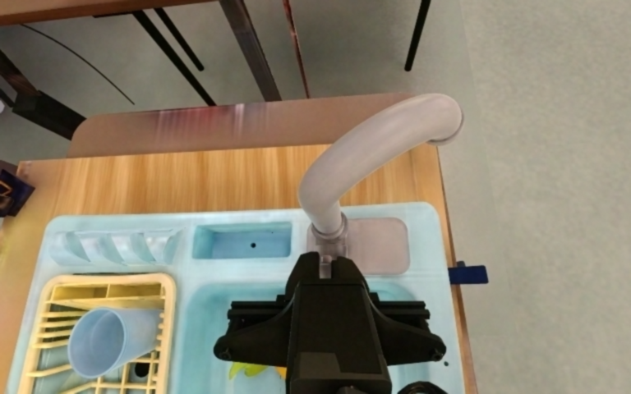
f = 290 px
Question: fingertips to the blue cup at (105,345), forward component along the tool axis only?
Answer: 3.0cm from the fingertips.

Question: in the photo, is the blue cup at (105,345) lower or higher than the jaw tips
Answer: The blue cup at (105,345) is lower in the photo.

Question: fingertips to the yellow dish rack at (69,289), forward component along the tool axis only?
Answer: 7.6cm from the fingertips.

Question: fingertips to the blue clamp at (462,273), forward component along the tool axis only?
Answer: 7.5cm from the fingertips.

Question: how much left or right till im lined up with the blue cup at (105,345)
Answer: 18.6cm left or so.

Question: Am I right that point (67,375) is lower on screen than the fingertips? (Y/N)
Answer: Y.

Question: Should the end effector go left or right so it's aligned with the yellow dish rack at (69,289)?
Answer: Left, no doubt.

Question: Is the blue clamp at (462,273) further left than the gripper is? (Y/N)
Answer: N.

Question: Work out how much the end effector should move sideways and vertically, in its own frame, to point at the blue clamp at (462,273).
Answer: The gripper should go 13.5cm right and 5.4cm down.

